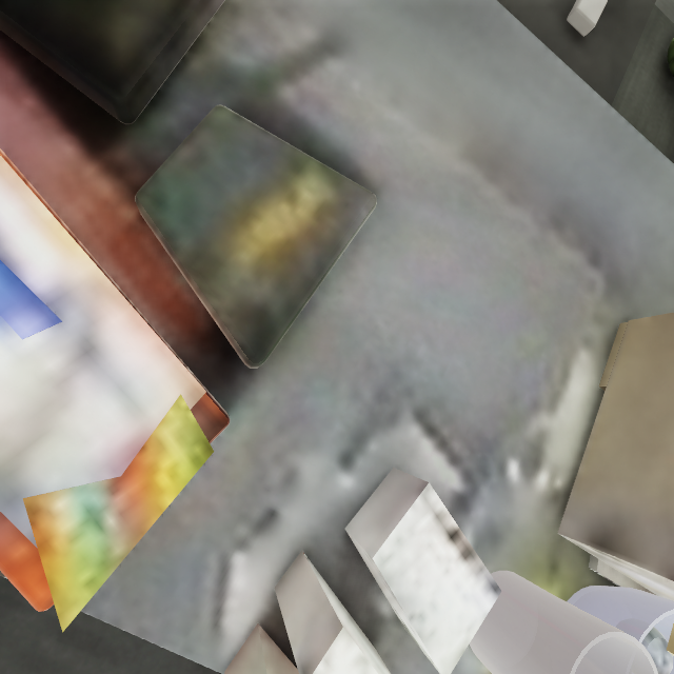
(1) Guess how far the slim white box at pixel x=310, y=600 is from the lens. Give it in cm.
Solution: approximately 21.8 centimeters
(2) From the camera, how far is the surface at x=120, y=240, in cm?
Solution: approximately 26.8 centimeters
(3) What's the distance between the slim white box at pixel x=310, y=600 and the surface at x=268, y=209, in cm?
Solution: approximately 25.5 centimeters
